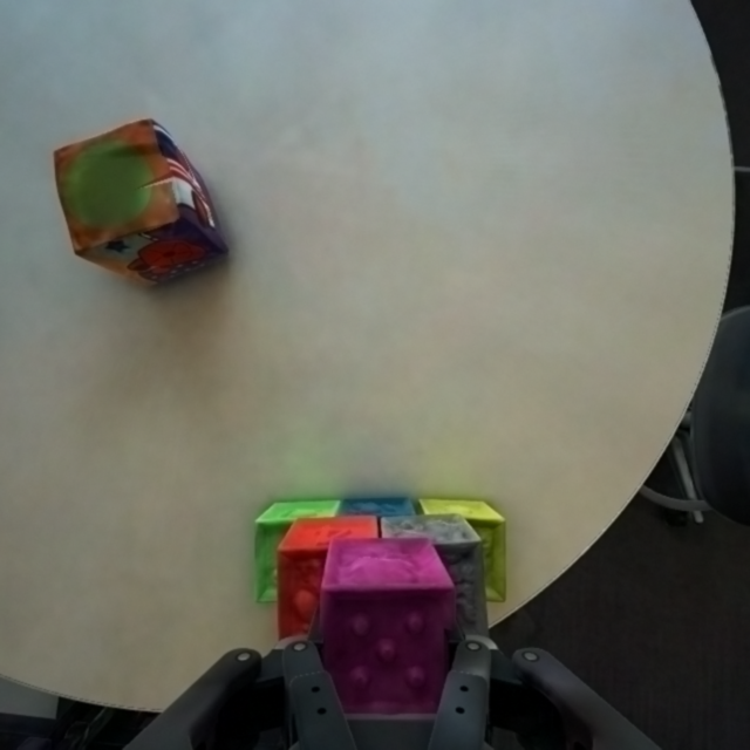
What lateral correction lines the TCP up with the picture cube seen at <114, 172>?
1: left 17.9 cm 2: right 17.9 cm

1

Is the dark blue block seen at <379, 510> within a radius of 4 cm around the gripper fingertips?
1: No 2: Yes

1

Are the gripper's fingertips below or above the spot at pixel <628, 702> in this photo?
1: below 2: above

2

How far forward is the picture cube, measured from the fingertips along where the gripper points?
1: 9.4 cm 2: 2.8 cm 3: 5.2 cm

3

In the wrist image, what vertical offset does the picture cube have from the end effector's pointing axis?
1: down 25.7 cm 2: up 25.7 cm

2

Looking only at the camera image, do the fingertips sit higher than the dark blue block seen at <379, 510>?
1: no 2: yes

1

